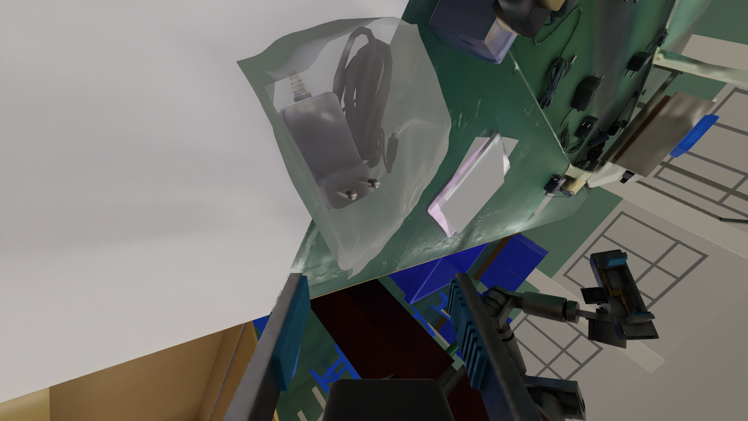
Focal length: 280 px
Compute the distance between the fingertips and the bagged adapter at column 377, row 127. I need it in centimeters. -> 8.6
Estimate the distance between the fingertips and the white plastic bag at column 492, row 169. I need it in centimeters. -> 35.2
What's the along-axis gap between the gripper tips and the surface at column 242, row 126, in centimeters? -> 4.6
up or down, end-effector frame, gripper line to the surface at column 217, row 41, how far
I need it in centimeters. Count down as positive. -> -11.7
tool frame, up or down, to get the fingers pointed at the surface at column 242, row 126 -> up
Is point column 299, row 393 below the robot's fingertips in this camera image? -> Yes.
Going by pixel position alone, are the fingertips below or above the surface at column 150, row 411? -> Above.
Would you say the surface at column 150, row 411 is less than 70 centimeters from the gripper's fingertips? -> Yes.
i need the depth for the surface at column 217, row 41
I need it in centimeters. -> 12.6
